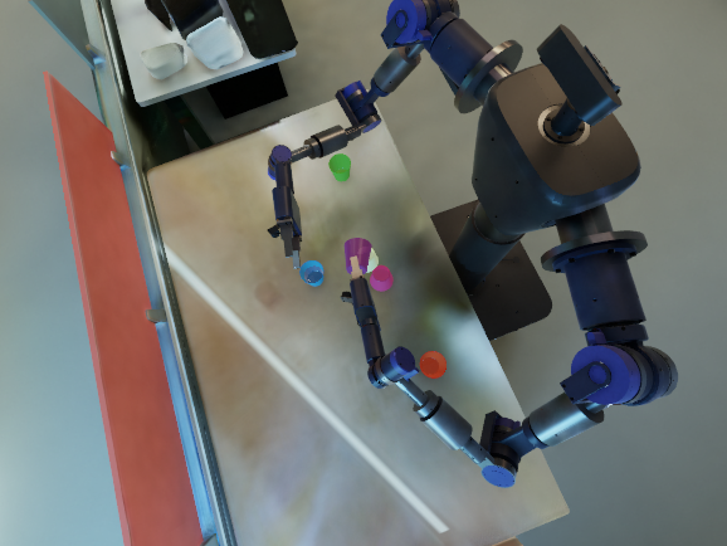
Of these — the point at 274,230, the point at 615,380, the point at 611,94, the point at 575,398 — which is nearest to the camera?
the point at 611,94

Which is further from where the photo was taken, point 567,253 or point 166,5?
point 166,5

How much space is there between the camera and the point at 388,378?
2.942ft

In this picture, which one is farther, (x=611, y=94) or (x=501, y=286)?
(x=501, y=286)

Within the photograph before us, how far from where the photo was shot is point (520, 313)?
165.4 centimetres

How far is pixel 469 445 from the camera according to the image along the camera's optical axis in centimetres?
91.9

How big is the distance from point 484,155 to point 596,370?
1.534 ft

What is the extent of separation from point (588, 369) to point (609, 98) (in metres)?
0.417

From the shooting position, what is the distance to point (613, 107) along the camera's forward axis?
1.868 ft

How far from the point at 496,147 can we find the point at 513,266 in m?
0.995

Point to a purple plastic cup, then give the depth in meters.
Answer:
[360,249], 1.109 meters

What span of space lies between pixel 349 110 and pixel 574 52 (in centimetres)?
79.3

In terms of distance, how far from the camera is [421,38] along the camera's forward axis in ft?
2.933

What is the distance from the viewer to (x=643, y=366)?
66.3 cm

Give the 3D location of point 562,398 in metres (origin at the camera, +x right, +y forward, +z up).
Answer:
(0.403, 0.843, -0.253)

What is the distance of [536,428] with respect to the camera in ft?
2.879

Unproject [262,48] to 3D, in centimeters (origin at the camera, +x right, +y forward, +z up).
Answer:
(-41.7, 163.4, 92.3)

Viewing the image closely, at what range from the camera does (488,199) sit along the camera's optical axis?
940 mm
